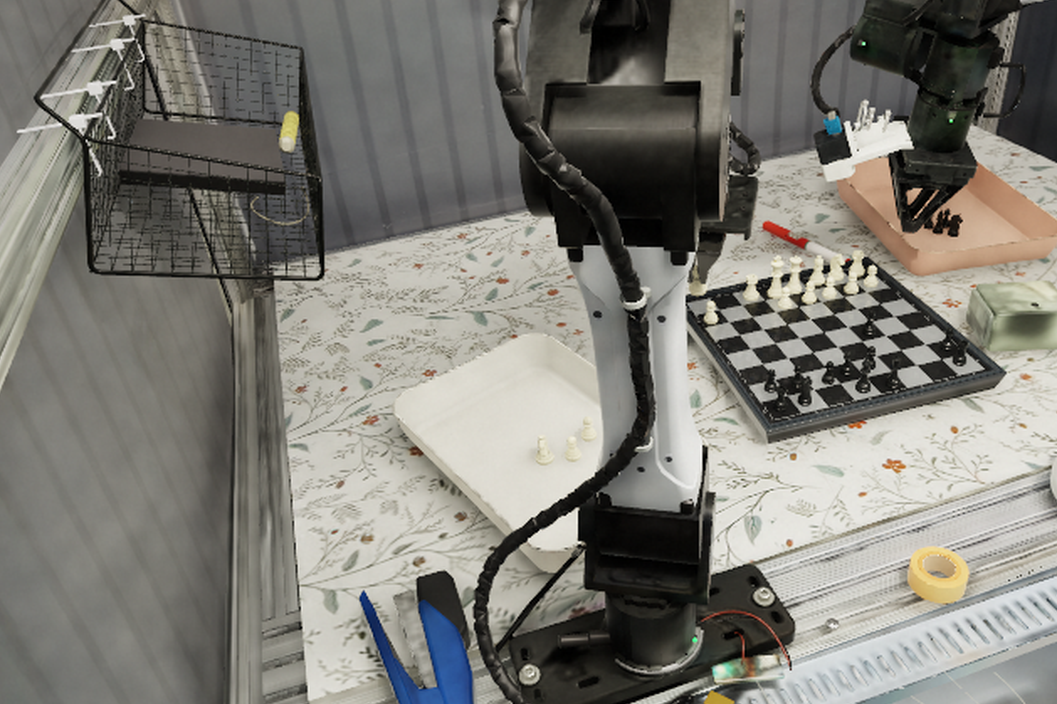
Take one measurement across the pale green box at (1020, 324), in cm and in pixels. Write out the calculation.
True size ≈ 7.4 cm
Endpoints: (1020, 282), (1020, 350)
Size in the image = 350 − 282 = 68 px
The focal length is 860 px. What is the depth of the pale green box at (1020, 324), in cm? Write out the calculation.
Depth = focal length × true size ÷ size in the image = 860 × 7.4 ÷ 68 = 93.6 cm
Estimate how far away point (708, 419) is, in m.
0.837
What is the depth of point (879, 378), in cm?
83.4
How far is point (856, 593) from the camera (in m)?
0.654
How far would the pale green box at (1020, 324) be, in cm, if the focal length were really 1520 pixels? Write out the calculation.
Depth = focal length × true size ÷ size in the image = 1520 × 7.4 ÷ 68 = 165.4 cm
